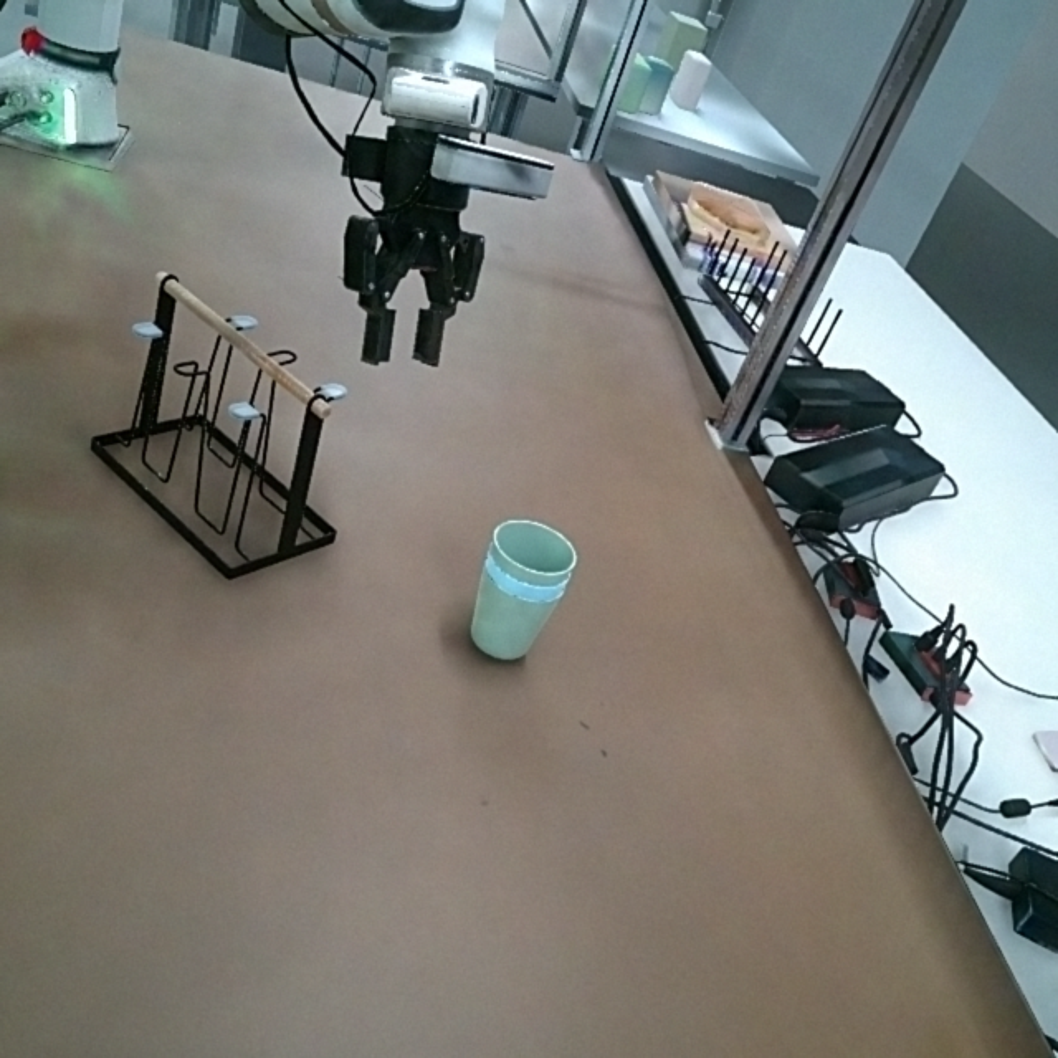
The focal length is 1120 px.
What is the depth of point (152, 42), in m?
2.239
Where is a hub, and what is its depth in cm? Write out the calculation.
Pixel: (858, 574)
Opposite edges: (828, 598), (875, 587)
Apparent size = sqrt((875 - 828)^2 + (598 - 587)^2) = 48 px
Physical size: about 5.6 cm
Depth = focal length * physical size / apparent size = 1120 * 5.6 / 48 = 130.7 cm
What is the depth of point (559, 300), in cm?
180.7
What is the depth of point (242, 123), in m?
2.017
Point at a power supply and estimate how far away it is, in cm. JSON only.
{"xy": [842, 488], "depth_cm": 146.0}
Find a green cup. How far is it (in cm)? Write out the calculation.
Pixel: (500, 632)
Opposite edges: (476, 604), (541, 626)
Apparent size = sqrt((541 - 476)^2 + (626 - 604)^2) = 69 px
Physical size: about 6.3 cm
Depth = focal length * physical size / apparent size = 1120 * 6.3 / 69 = 102.3 cm
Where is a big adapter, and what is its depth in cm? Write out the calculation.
Pixel: (1038, 918)
Opposite edges: (1028, 940), (1049, 897)
Apparent size = sqrt((1049 - 1028)^2 + (940 - 897)^2) = 48 px
Physical size: about 4.1 cm
Depth = focal length * physical size / apparent size = 1120 * 4.1 / 48 = 95.7 cm
